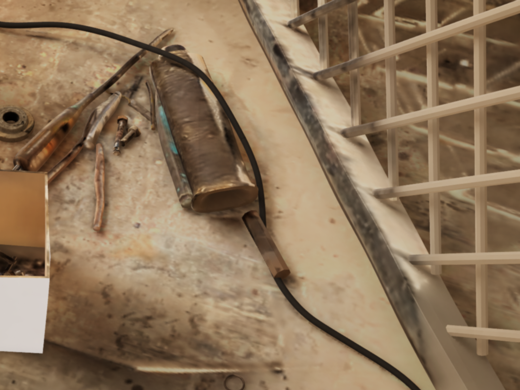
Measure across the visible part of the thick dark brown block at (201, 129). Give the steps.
True size ~ 7.5 cm
Opposite edges: (173, 139), (229, 121)
Size in the image = sqrt((229 - 173)**2 + (139 - 121)**2) = 59 px
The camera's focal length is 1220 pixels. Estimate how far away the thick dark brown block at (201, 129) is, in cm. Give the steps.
Distance = focal length * true size / size in the image = 1220 * 7.5 / 59 = 155.1 cm
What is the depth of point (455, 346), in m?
1.27
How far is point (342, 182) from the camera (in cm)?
140.3
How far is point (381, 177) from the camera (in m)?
1.42
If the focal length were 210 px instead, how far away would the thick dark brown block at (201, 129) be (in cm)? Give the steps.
Distance = focal length * true size / size in the image = 210 * 7.5 / 59 = 26.7 cm
